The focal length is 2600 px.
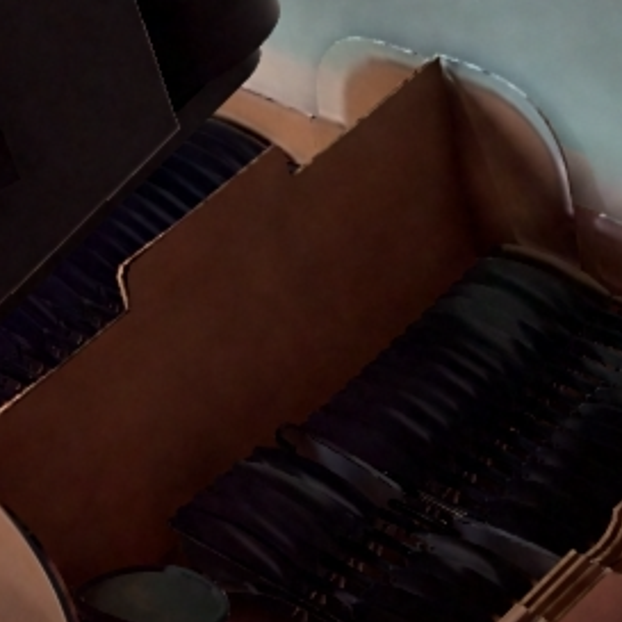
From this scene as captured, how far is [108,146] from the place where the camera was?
48.0 centimetres

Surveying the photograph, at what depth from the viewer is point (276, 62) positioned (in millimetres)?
1035

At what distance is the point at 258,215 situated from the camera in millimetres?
908

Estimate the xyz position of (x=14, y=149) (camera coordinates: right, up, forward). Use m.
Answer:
(-0.052, 0.029, 0.459)

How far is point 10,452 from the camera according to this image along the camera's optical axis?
2.776 feet

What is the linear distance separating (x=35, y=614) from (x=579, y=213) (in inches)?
10.53

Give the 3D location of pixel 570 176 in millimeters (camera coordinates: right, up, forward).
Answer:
(96, 50, 964)

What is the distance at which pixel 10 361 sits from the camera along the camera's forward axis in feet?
3.232

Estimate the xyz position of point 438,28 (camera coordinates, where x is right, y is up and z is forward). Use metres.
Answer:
(0.047, 0.105, 0.961)

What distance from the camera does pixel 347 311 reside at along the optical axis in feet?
3.172

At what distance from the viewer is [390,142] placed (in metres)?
0.956

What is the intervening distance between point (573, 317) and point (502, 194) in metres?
0.060

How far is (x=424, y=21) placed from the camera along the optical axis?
964mm

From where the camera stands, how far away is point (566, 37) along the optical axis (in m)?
0.917
